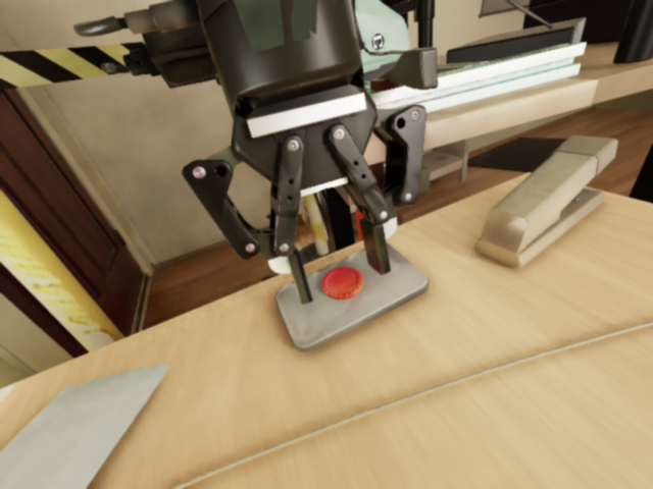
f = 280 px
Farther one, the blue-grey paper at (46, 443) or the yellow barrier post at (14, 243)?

The yellow barrier post is deeper.

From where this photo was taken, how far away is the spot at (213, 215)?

Close to 14.6cm.

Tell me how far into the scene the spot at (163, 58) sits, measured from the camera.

17.9cm from the camera.

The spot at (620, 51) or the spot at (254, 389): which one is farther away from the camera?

That's the spot at (620, 51).

